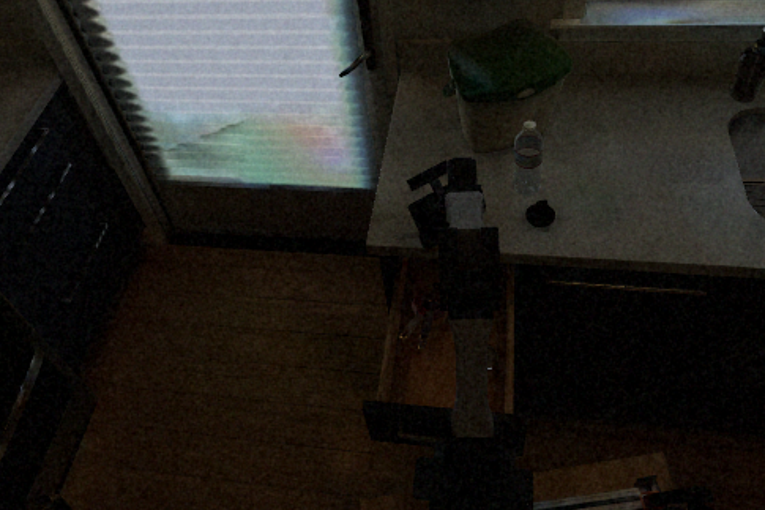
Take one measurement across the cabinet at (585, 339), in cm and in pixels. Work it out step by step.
Real span ≈ 41.2 cm
Edges: (520, 333), (690, 351)
Apparent span = √((690 − 520)² + (351 − 333)²) = 171 px
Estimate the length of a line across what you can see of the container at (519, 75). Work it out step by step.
Real span ≈ 26.8 cm
Edges: (457, 100), (572, 65)
Apparent span = √((572 − 457)² + (100 − 65)²) = 120 px
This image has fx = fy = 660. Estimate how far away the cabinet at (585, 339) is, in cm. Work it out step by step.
Depth = focal length × real span / apparent span = 660 × 41.2 / 171 = 159.0 cm
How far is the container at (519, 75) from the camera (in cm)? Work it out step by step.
Depth = focal length × real span / apparent span = 660 × 26.8 / 120 = 147.4 cm
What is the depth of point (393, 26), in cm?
181.3
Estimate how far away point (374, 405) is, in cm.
128.7
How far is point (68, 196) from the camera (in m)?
2.220
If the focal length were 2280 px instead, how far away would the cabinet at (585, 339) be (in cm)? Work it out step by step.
Depth = focal length × real span / apparent span = 2280 × 41.2 / 171 = 549.3 cm
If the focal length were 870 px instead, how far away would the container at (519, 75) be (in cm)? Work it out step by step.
Depth = focal length × real span / apparent span = 870 × 26.8 / 120 = 194.3 cm
